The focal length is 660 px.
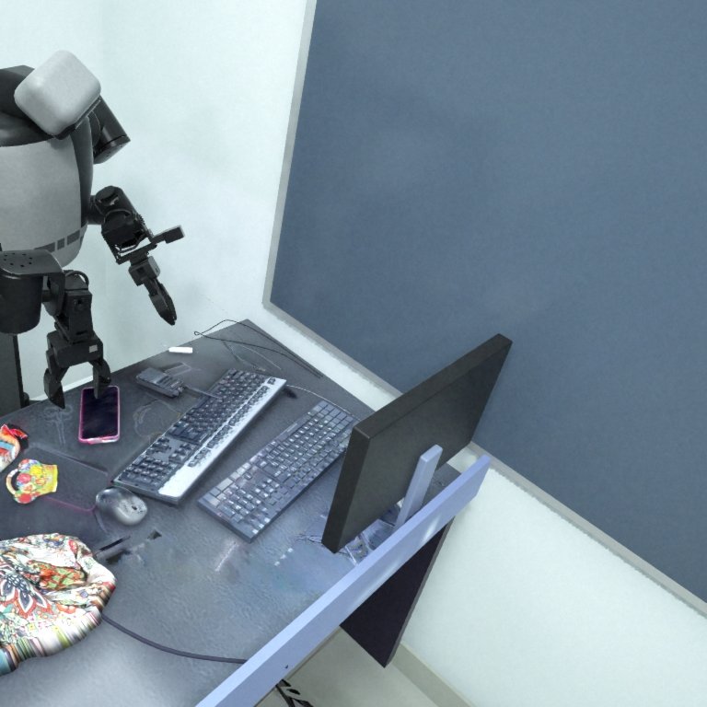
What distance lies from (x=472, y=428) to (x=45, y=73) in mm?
1080

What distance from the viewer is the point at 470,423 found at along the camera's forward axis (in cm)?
137.9

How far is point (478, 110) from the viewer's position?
1.22 metres

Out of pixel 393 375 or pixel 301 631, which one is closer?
pixel 301 631

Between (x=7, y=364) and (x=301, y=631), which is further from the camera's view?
(x=7, y=364)

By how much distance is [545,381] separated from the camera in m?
1.32

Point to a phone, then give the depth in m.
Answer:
(93, 410), 1.471 m

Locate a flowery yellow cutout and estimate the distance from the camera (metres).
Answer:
(29, 479), 1.300 metres

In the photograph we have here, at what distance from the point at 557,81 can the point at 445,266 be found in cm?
41.6

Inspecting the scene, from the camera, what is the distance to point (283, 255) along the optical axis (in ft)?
5.55

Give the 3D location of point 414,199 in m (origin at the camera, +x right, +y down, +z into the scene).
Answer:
(0.128, -0.322, 1.375)

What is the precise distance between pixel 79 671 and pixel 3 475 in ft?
1.49

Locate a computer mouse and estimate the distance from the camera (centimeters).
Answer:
(120,504), 126.3 centimeters

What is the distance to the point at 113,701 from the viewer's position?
100.7 centimetres

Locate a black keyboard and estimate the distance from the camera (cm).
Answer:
(241, 498), 134.1 cm

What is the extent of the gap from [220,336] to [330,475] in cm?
55.8

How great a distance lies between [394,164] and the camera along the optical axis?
1378 mm

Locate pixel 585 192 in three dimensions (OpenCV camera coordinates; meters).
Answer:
(0.403, -0.278, 1.141)

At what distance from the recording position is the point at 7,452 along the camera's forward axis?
131.9cm

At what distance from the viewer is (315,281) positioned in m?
1.65

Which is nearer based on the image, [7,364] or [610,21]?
[610,21]
